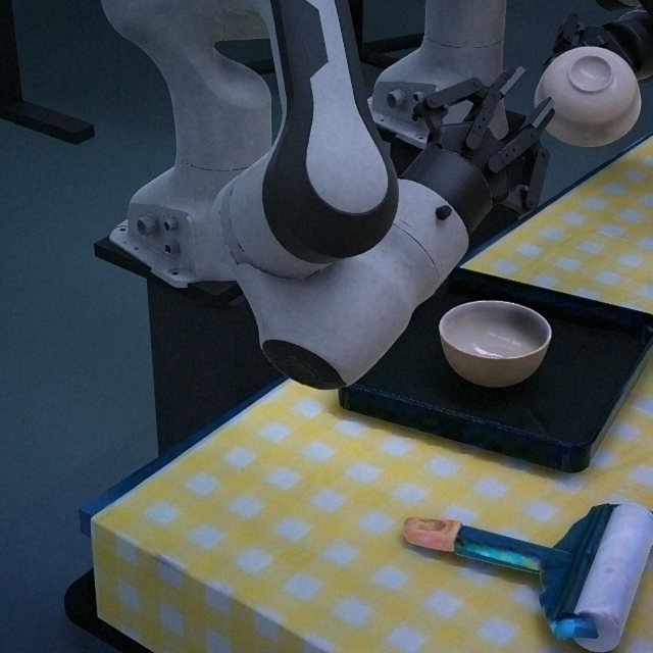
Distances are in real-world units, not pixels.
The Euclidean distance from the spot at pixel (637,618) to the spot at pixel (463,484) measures 23cm.
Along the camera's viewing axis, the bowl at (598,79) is 159cm out.
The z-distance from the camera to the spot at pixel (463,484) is 141cm.
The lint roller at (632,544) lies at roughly 127cm from the camera.
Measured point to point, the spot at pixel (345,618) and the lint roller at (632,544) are 26cm apart.
